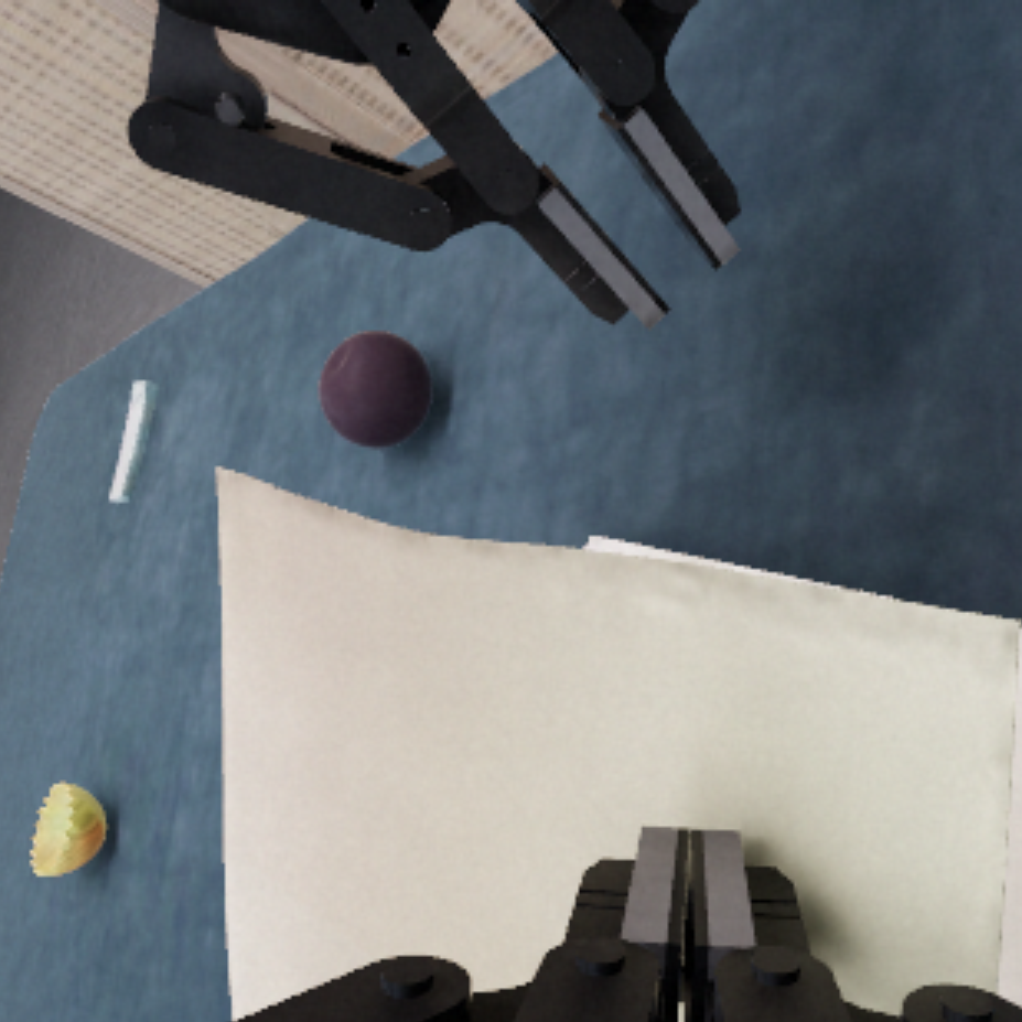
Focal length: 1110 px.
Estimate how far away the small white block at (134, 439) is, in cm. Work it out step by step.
Physical size ~ 7.7 cm
Edge pixels: (121, 502), (147, 380)
Size in pixels = sqrt((147 - 121)**2 + (502 - 380)**2) = 125 px
Depth = focal length * physical size / size in pixels = 1110 * 7.7 / 125 = 68.4 cm
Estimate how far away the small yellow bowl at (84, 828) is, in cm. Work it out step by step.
Physical size ~ 4.2 cm
Edge pixels: (61, 872), (80, 787)
Size in pixels = sqrt((80 - 61)**2 + (872 - 787)**2) = 87 px
Depth = focal length * physical size / size in pixels = 1110 * 4.2 / 87 = 53.6 cm
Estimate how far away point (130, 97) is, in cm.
101.8
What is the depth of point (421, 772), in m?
0.218
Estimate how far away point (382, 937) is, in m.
0.236
